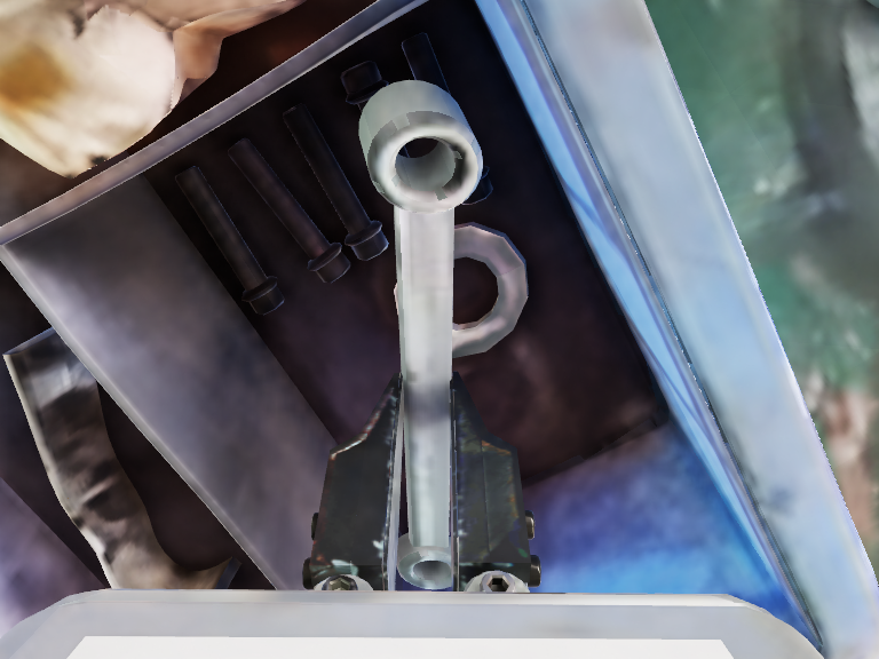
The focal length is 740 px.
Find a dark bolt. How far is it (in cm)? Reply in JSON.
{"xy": [250, 277], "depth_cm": 20.5}
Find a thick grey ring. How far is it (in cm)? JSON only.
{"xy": [485, 251], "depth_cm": 20.5}
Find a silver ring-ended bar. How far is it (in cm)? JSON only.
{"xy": [397, 116], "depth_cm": 12.0}
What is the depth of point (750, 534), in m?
0.17
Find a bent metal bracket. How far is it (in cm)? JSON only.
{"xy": [53, 421], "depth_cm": 21.0}
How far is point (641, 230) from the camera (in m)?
0.11
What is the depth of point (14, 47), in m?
0.12
